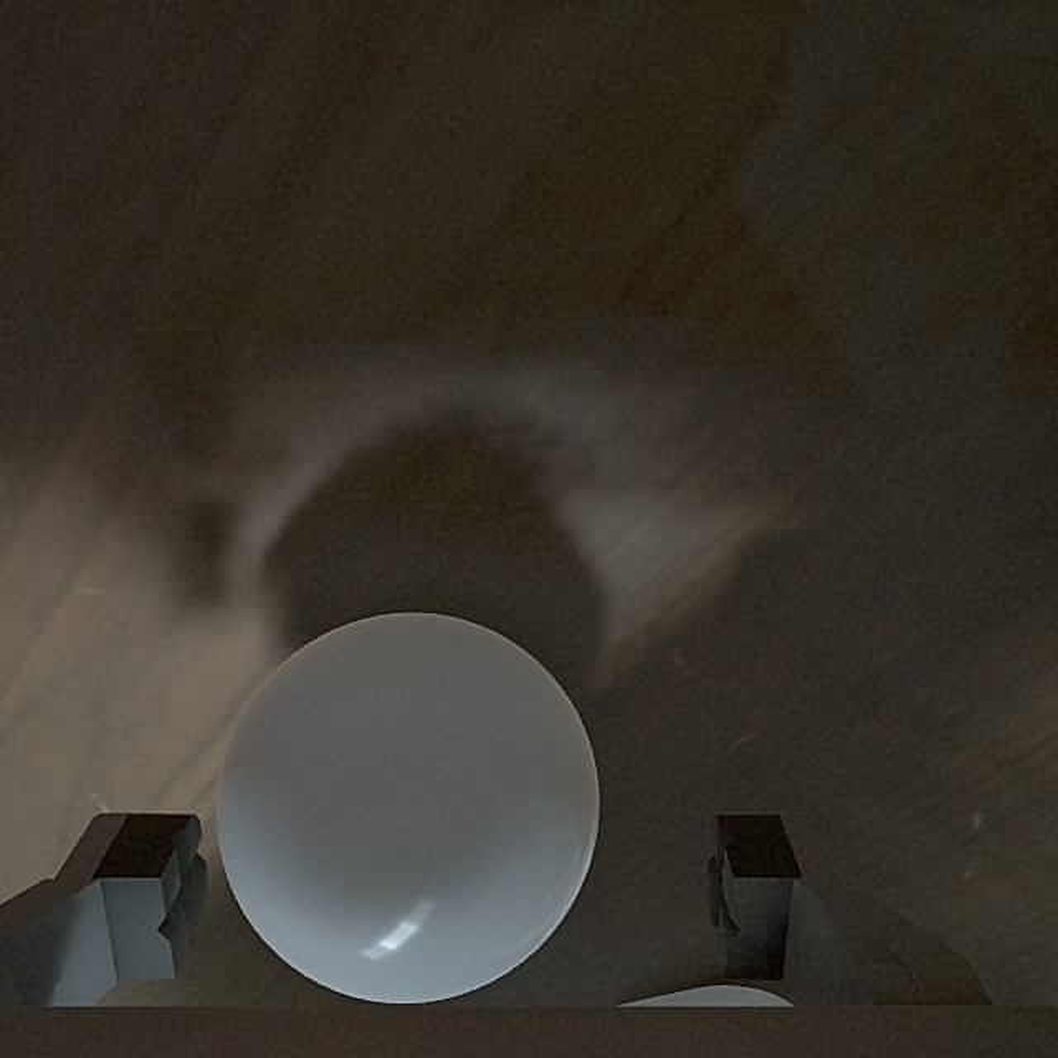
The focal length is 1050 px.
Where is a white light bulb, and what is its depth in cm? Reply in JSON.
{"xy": [374, 853], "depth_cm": 13.9}
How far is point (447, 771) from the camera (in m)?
0.143
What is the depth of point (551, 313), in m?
0.144
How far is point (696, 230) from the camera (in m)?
0.135
